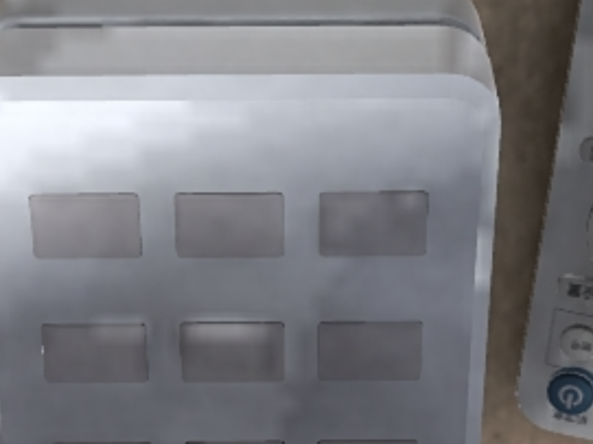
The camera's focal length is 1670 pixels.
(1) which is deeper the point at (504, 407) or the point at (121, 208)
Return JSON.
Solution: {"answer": "point at (504, 407)"}
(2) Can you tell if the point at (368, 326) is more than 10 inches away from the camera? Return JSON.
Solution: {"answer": false}
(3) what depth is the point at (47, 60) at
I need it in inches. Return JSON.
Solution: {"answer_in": 5.8}
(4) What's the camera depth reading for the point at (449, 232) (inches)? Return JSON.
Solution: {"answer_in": 6.0}
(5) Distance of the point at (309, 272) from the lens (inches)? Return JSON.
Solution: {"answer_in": 6.1}
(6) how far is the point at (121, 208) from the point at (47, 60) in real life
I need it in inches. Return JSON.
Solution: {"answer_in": 0.6}
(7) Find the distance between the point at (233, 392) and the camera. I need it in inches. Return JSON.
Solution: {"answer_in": 6.3}
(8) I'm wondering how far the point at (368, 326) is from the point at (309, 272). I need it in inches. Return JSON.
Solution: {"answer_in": 0.3}
